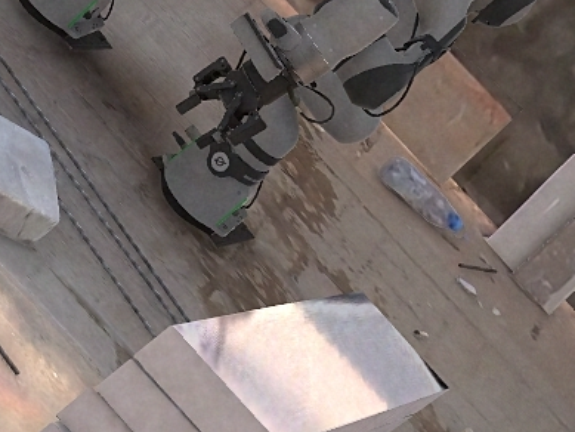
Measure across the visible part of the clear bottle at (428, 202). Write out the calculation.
True span ≈ 26.8 cm
Edge pixels: (386, 159), (462, 236)
Span in the image = √((462 − 386)² + (236 − 159)²) = 108 px
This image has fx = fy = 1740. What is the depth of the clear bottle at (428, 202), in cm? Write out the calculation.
Depth = focal length × true span / span in the image = 1740 × 26.8 / 108 = 431.8 cm
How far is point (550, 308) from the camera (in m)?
4.292
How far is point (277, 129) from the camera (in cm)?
303.9
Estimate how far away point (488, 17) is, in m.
2.934
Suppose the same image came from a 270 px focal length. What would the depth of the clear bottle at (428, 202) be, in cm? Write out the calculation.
Depth = focal length × true span / span in the image = 270 × 26.8 / 108 = 67.0 cm
